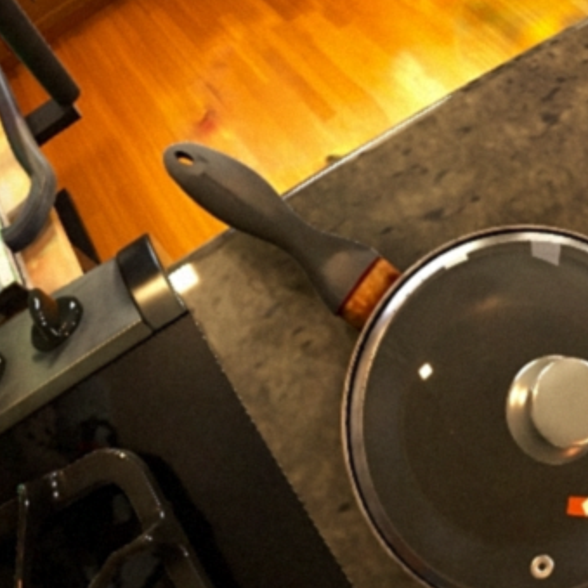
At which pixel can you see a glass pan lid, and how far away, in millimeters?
[469,457], 229 millimeters

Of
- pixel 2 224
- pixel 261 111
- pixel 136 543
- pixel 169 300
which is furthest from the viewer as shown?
pixel 261 111

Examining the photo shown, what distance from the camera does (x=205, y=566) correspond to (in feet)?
0.918

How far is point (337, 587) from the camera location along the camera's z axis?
268mm

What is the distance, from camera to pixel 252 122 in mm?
1483

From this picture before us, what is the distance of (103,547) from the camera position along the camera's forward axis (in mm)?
290

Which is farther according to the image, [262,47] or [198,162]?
[262,47]

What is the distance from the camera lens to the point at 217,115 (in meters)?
1.508

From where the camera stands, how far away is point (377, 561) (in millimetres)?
273

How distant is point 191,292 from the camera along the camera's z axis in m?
0.338

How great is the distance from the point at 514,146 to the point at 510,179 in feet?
0.088

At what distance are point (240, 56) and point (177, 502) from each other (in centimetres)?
154.3

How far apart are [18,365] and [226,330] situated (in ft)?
0.528

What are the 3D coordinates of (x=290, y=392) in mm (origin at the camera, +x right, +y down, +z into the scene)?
(-2, 57, 310)

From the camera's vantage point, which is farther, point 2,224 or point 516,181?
point 2,224

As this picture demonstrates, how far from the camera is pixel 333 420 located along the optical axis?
0.989 ft

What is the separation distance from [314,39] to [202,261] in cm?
144.1

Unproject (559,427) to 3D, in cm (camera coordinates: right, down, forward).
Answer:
(11.0, 5.4, 20.3)
